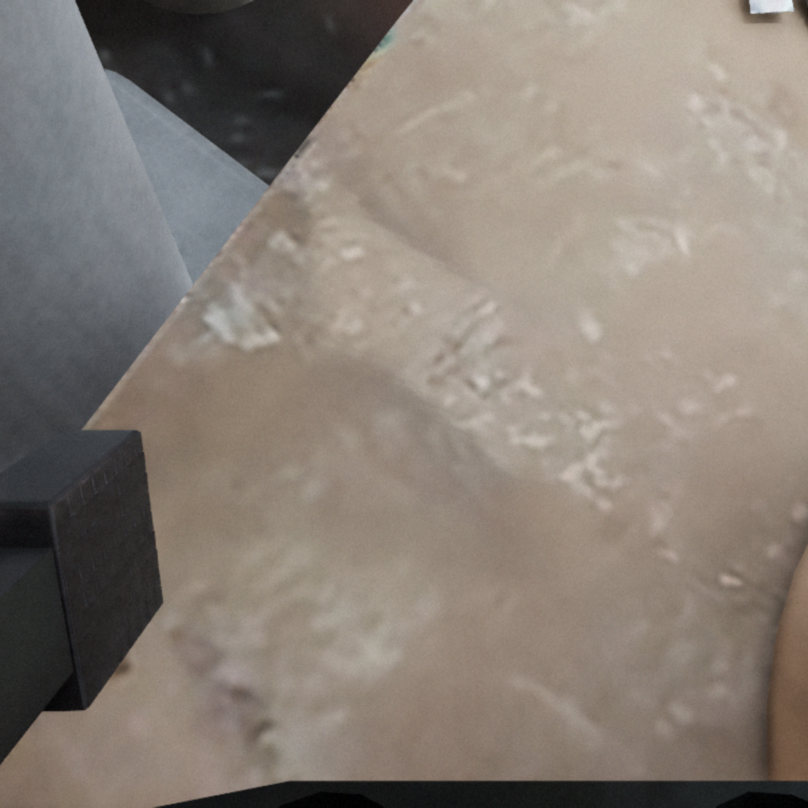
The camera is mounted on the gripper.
(1) How far must you still advance to be level with the surface at (576, 592)?
Solution: 5.3 inches
(2) fingertips to the surface at (800, 384) under 20 inches? Return a boolean.
Solution: true
(3) Side of the surface at (576, 592) with respect to the end effector: left or right?
Solution: right
